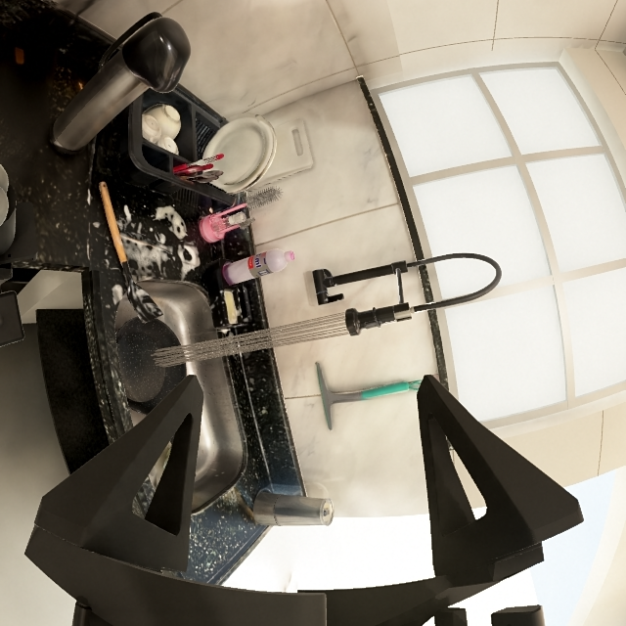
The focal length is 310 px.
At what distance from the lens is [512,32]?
0.560m

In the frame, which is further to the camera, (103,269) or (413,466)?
(413,466)

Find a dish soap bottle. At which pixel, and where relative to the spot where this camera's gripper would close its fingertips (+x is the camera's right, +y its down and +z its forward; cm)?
(243, 273), offset (-20.0, -14.3, 74.8)

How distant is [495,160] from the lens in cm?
78.5

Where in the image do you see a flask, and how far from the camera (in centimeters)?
(152, 43), 30.4 centimeters

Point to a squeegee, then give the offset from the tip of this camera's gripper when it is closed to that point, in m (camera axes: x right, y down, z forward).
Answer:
(327, 393), offset (0.043, 0.209, 0.766)

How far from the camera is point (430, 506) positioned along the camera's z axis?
0.096m

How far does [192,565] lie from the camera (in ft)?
1.758

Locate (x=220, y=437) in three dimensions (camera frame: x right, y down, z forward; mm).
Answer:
(-304, 410, 924)

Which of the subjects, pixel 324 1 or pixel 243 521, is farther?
pixel 243 521

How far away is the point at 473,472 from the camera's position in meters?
0.070

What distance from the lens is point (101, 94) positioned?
0.362 metres

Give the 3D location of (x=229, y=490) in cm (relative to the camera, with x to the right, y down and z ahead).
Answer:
(-23.9, 50.8, 75.8)

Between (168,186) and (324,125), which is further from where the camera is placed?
(324,125)

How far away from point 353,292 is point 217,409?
0.562 m

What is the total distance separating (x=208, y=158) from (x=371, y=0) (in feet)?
2.105

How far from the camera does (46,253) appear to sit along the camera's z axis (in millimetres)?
419

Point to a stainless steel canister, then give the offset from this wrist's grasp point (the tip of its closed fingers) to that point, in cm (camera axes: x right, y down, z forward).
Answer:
[298,508], offset (-4.1, 54.7, 66.5)

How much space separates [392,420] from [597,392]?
71.0cm

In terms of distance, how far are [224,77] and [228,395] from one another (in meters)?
1.006

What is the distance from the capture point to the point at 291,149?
92.2 centimetres
